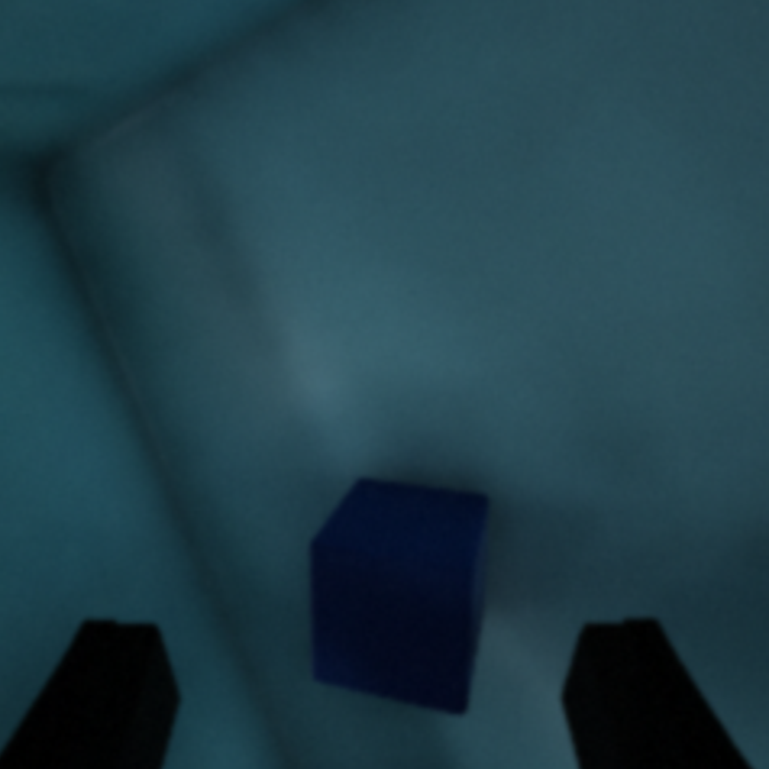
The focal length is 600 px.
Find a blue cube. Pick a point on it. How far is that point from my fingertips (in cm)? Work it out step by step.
Where the fingertips would meet: at (370, 617), depth ≈ 11.1 cm
Blue cube: at (418, 550), depth ≈ 12.0 cm
Ahead = object depth - fingertip depth = 12.0 - 11.1 = 0.9 cm
Right of the fingertips ≈ 0.9 cm
Down from the fingertips ≈ -0.9 cm
Distance = √(ahead² + right² + down²) = √(0.9² + 0.9² + (-0.9)²) = 1.6 cm
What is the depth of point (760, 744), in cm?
13.9
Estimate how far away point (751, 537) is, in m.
0.130
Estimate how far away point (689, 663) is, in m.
0.140
